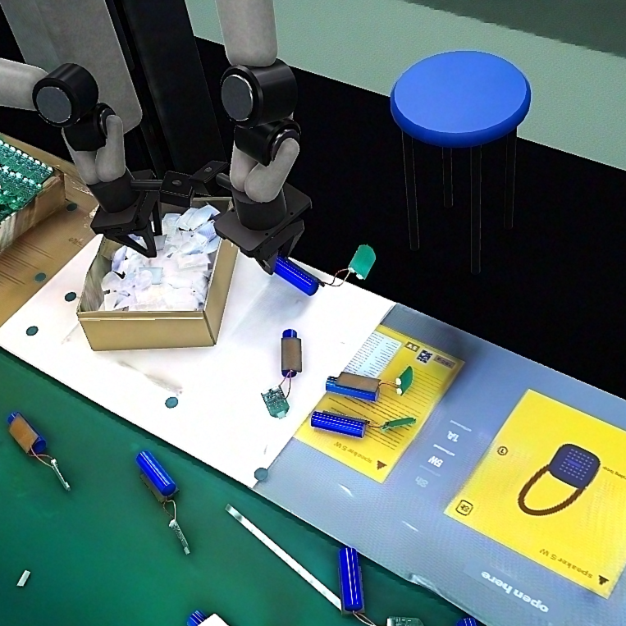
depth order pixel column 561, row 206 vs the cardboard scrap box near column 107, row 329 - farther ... pixel column 561, row 206
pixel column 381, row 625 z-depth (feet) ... 3.4
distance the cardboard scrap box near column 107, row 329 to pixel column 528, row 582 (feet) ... 2.1
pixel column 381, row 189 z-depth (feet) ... 8.3
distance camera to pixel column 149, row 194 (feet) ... 4.2
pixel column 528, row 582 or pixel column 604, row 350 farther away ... pixel column 604, row 350
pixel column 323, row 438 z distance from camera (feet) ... 3.8
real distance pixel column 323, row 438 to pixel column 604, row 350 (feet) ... 3.7
